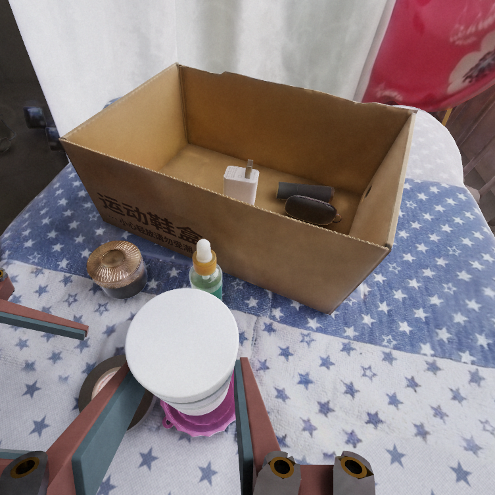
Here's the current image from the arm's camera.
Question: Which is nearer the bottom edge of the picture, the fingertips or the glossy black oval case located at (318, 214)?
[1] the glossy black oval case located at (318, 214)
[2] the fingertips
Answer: 2

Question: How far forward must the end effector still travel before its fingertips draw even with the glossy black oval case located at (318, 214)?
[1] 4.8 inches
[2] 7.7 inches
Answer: 2

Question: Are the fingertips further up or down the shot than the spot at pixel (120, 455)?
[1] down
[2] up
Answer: 2

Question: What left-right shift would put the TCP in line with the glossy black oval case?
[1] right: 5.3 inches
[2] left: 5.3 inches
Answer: 1

